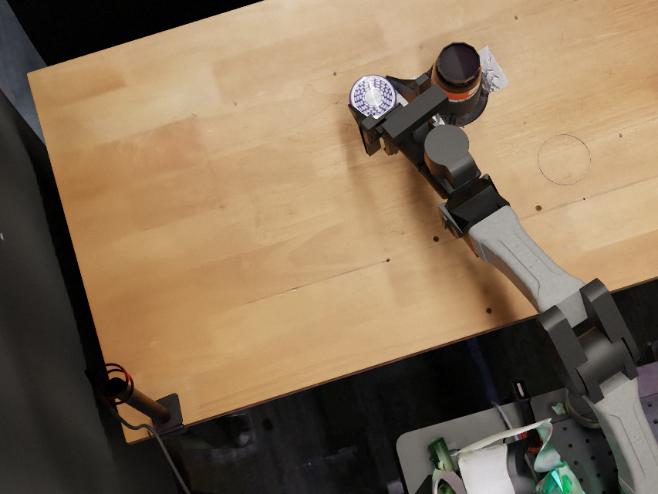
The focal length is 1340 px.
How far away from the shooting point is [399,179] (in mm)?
1998

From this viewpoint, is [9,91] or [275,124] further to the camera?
[9,91]

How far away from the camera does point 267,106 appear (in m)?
2.031

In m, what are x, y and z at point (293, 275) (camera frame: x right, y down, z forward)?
(-0.052, 0.043, 1.969)

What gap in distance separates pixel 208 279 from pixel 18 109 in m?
1.162

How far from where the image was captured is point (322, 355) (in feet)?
6.368

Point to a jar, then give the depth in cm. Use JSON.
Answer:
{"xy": [455, 73], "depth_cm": 189.9}

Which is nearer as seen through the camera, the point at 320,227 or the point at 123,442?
the point at 320,227

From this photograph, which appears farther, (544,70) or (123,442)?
(123,442)

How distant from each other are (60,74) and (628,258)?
2.959 ft

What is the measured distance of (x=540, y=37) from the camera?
2043 mm

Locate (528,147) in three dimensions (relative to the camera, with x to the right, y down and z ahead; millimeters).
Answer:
(298, -149, 2003)

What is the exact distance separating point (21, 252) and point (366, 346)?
50.6 cm

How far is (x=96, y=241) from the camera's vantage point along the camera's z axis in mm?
1991

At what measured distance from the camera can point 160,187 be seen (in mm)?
2007

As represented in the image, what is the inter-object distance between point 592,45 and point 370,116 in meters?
0.459

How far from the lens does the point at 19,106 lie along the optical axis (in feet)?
9.702

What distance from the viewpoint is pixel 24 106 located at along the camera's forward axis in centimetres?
295.6
